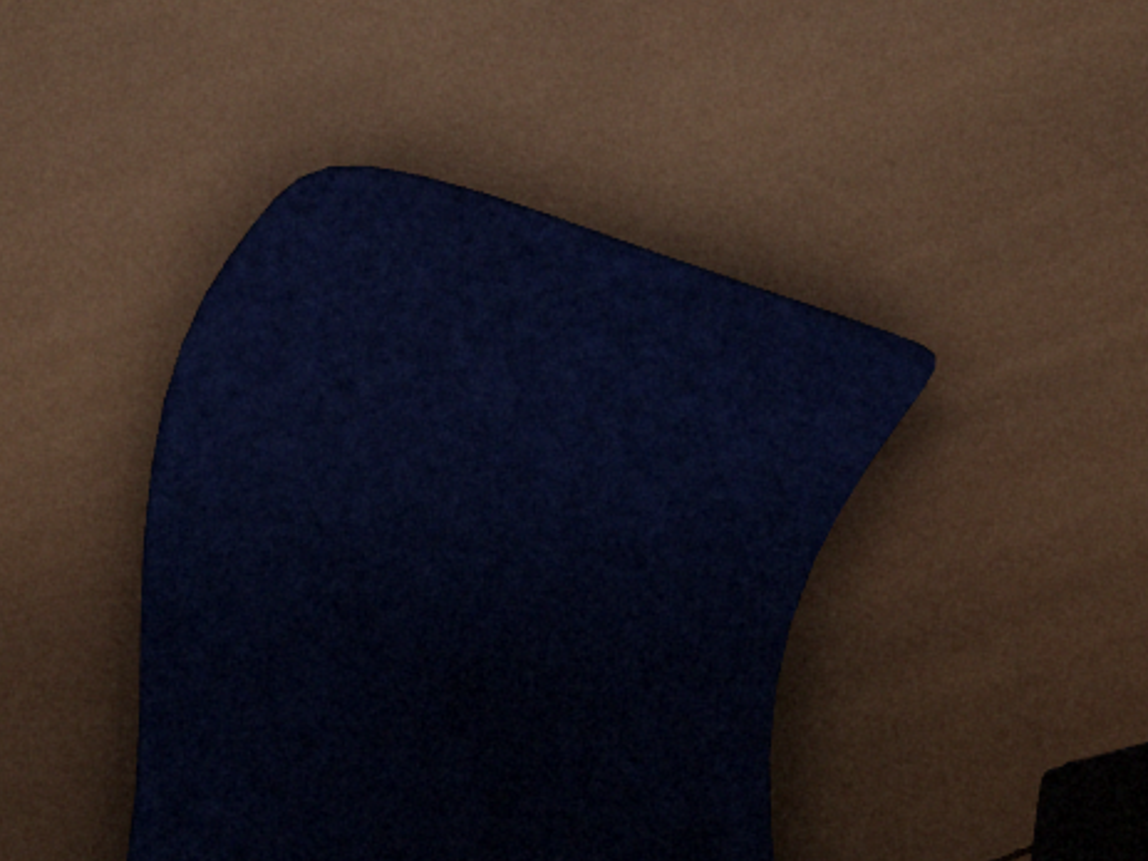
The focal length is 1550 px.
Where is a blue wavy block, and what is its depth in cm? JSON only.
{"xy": [350, 542], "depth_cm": 15.7}
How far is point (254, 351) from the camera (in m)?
0.160
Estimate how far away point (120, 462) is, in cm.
17.7
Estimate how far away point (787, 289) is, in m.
0.179
